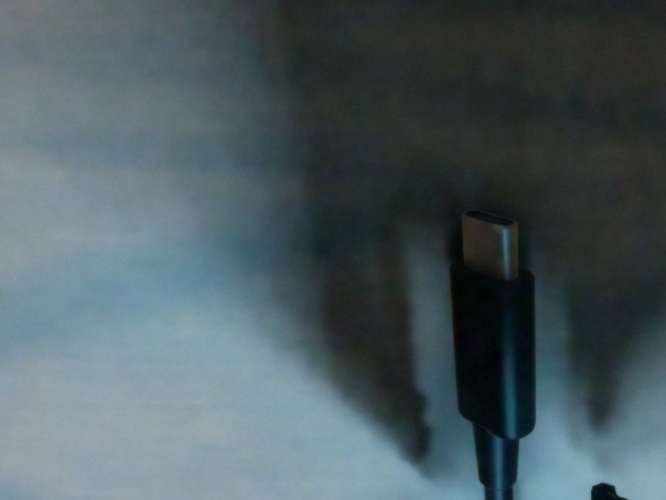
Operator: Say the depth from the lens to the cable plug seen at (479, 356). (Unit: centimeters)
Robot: ~8.7 cm
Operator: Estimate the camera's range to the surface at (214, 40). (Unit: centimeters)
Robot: ~8.6 cm
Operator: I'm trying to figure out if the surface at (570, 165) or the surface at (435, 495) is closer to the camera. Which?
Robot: The surface at (570, 165)
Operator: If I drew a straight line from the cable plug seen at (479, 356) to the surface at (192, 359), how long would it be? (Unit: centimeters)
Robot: ~4.2 cm
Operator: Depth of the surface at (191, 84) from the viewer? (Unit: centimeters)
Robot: ~8.9 cm
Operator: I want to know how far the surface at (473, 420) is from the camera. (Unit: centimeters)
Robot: ~9.3 cm
